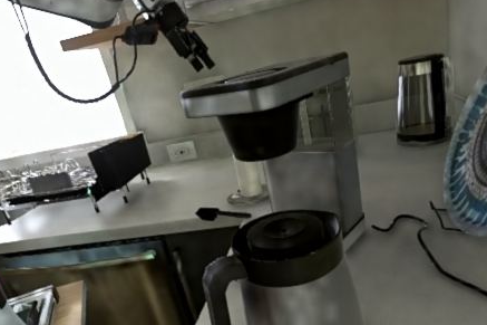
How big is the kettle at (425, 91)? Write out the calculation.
Real span: about 24.9 cm
Opposite edges: (425, 53), (425, 140)
Span in pixels = 140 - 53 = 87 px
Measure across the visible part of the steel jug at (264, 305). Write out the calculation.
Real span: about 17.4 cm
Opposite edges: (210, 319), (354, 284)
Span in pixels = sqrt((354 - 210)^2 + (319 - 284)^2) = 148 px
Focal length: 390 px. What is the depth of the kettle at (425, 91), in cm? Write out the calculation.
Distance = focal length * real span / span in pixels = 390 * 24.9 / 87 = 111.6 cm
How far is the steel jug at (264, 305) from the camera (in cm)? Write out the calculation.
Distance = focal length * real span / span in pixels = 390 * 17.4 / 148 = 45.9 cm
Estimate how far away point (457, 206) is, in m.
0.76
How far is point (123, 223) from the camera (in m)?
1.14
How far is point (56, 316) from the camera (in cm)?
97.4
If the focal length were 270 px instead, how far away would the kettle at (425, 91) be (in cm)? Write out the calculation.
Distance = focal length * real span / span in pixels = 270 * 24.9 / 87 = 77.3 cm
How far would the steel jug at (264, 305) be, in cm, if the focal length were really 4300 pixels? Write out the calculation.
Distance = focal length * real span / span in pixels = 4300 * 17.4 / 148 = 505.5 cm
